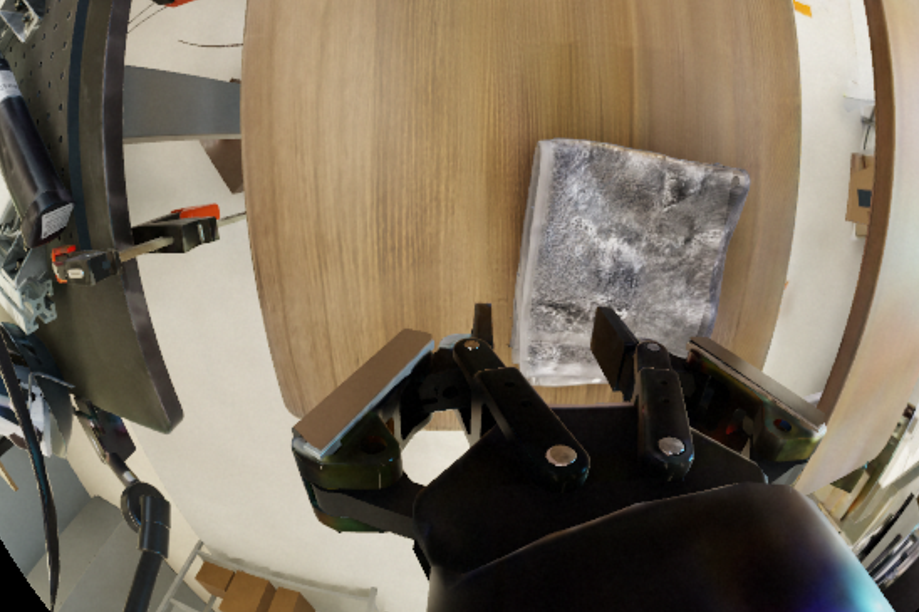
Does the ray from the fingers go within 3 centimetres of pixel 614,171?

no

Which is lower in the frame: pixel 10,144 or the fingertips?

the fingertips

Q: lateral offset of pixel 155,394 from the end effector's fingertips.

left: 29.2 centimetres

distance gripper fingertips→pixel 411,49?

19.0 centimetres

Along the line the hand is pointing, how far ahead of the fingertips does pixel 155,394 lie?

2.6 centimetres

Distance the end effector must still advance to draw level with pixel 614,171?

6.7 centimetres

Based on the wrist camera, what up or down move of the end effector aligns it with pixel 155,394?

down: 9.0 centimetres

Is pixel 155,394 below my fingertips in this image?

yes

